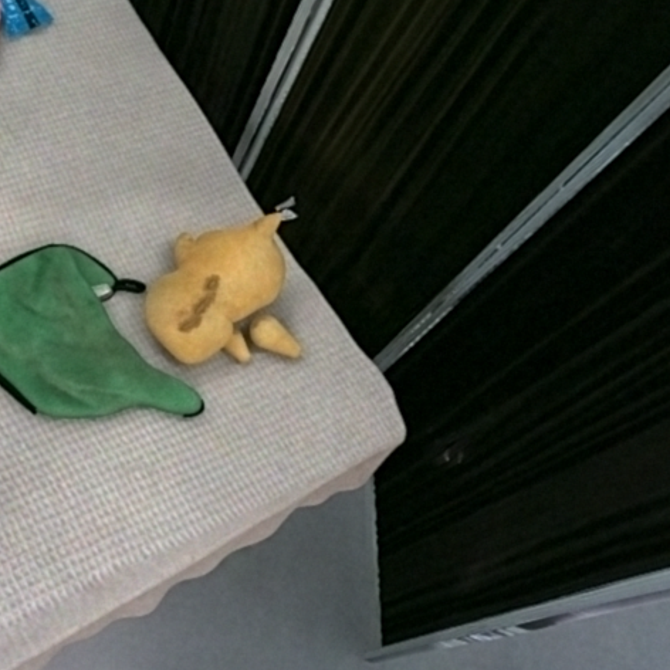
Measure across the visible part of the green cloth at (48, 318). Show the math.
True size ≈ 22.6 cm
Opposite edges: (17, 255), (98, 417)
Apparent size = √((98 - 17)² + (417 - 255)²) = 181 px
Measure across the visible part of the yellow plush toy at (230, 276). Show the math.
True size ≈ 14.0 cm
Opposite edges: (174, 252), (276, 297)
Apparent size = √((276 - 174)² + (297 - 252)²) = 111 px
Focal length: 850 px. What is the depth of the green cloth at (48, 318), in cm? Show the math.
Depth = focal length · true size / apparent size = 850 · 22.6 / 181 = 106.1 cm
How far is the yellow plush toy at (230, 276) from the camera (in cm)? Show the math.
Depth = focal length · true size / apparent size = 850 · 14.0 / 111 = 107.2 cm
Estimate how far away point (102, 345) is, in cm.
101.0
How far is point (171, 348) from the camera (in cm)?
101.3
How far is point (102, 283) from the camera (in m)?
1.059
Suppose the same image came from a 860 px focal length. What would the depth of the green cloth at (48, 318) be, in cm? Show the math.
Depth = focal length · true size / apparent size = 860 · 22.6 / 181 = 107.4 cm
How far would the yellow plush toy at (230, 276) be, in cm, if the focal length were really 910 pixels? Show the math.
Depth = focal length · true size / apparent size = 910 · 14.0 / 111 = 114.8 cm
